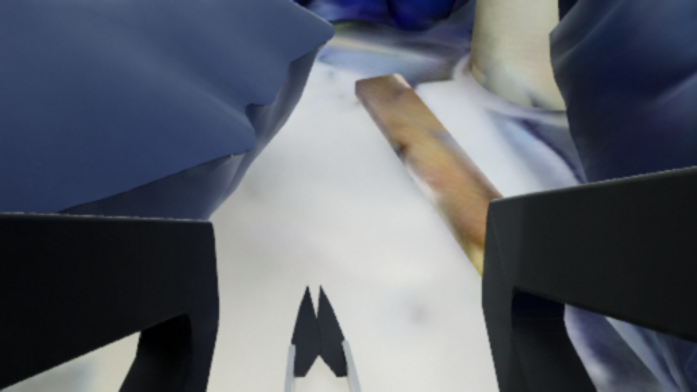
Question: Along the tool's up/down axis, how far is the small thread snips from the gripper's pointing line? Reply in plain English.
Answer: Offset is 78 mm down.

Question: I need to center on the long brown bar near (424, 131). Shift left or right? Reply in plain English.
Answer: Right, that's it.

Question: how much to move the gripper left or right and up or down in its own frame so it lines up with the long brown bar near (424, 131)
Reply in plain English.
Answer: You'd move 36 mm to the right and 34 mm down.

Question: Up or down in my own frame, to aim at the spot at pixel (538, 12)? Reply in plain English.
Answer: Up, in its own frame.

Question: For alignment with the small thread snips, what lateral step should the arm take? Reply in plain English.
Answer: Looks like 13 mm to the left.

